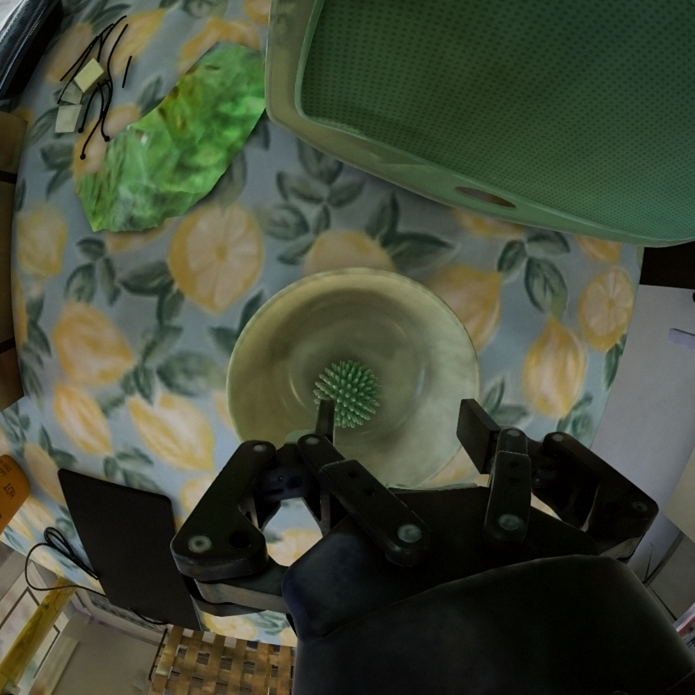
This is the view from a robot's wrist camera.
Compare the depth of the chair at x=284, y=678 and the black cable at x=89, y=573. Which is farther?
a) the chair b) the black cable
a
Compare the depth of the point at x=568, y=45 and the small square block at x=70, y=123. Which is farther?
a) the point at x=568, y=45 b) the small square block at x=70, y=123
b
Compare the depth of the dark tablet at x=150, y=573 and the thin black strands at x=104, y=114. Which is farther?
a) the dark tablet b) the thin black strands
a
Compare the depth of the crinkled green sheet at x=165, y=150 and the point at x=104, y=284. Which is farther?
a) the crinkled green sheet at x=165, y=150 b) the point at x=104, y=284
b
Compare the depth of the point at x=590, y=456 and the green spiky ball at x=346, y=387. Which is farther?
a) the green spiky ball at x=346, y=387 b) the point at x=590, y=456
a
